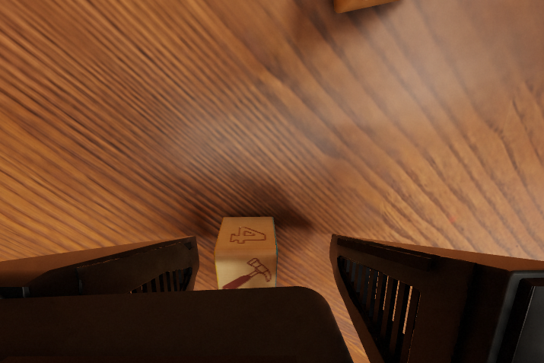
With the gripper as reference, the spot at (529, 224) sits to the right.
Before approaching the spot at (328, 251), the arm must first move 4.3 centimetres right and 1.5 centimetres down.
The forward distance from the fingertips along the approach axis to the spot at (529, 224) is 1.6 centimetres.
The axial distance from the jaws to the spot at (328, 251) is 1.8 centimetres.
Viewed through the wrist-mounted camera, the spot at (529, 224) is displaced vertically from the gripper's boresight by 0.6 centimetres up.
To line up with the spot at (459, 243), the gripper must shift right.
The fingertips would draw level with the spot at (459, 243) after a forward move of 1.9 centimetres.
